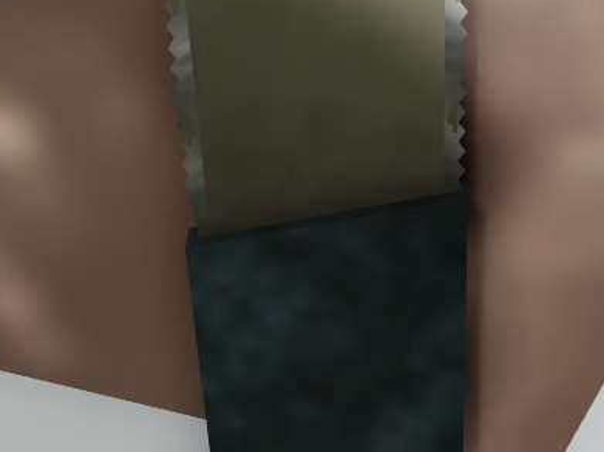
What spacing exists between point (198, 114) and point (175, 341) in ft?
0.069

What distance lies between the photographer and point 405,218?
2.86 inches

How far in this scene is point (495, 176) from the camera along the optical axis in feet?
0.250

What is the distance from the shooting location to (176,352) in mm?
84

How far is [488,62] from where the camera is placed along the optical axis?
72 millimetres

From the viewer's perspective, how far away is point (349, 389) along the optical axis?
80 millimetres

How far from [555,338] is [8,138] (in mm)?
44

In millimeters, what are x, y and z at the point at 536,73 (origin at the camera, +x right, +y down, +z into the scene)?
(16, -11, 72)

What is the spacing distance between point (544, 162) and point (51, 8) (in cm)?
3.6

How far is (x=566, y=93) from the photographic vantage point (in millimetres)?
73

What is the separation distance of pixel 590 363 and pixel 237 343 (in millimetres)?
29

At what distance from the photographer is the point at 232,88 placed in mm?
70

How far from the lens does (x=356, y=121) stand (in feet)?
0.232

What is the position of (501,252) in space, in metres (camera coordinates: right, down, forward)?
(0.015, 0.002, 0.079)

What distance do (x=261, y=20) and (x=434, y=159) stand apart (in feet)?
0.050

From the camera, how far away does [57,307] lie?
0.082m

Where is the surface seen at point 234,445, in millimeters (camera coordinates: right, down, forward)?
(-5, 17, 82)
